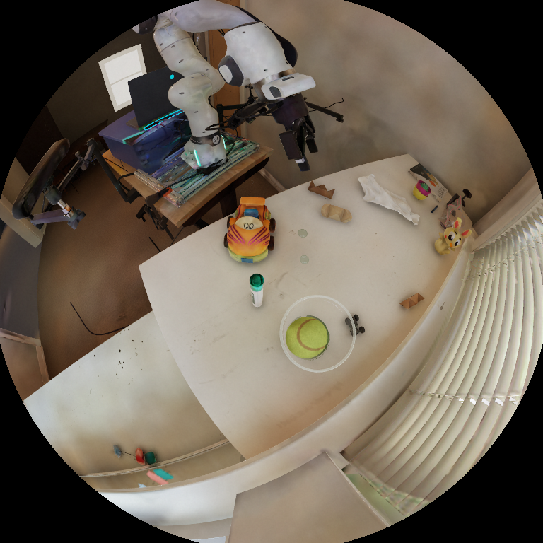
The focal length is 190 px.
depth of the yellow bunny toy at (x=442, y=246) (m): 0.388
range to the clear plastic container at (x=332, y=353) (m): 0.242
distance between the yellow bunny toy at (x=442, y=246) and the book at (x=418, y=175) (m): 0.370
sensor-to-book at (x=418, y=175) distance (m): 0.549
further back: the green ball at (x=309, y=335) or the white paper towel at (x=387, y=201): white paper towel
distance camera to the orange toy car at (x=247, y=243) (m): 0.328
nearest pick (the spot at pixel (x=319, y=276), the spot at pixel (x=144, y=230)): spot at pixel (x=319, y=276)
